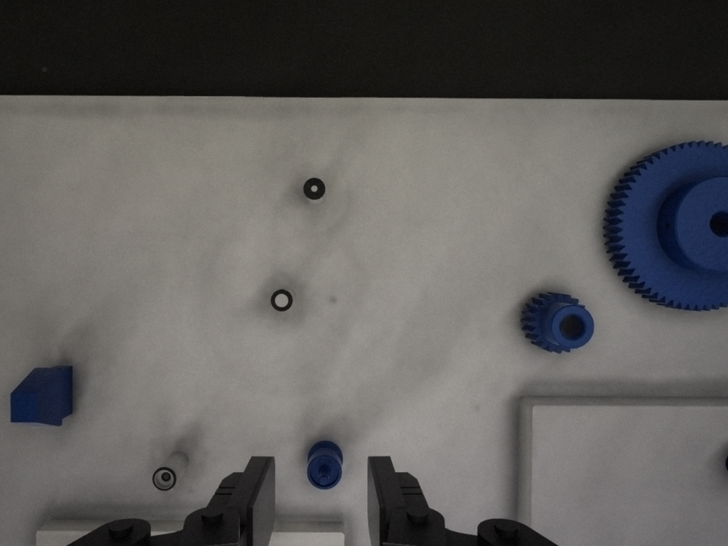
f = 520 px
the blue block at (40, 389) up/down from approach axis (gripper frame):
2.8 centimeters up
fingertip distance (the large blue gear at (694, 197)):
15.8 centimeters
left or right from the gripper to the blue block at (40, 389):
left
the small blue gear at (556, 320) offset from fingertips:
8.0 centimeters to the right; 5.0 centimeters up; 2.2 centimeters forward
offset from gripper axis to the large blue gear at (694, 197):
12.7 centimeters to the right; 9.2 centimeters up
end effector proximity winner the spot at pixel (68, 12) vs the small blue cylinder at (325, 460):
the small blue cylinder at (325, 460)
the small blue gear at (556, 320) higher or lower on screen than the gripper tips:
higher
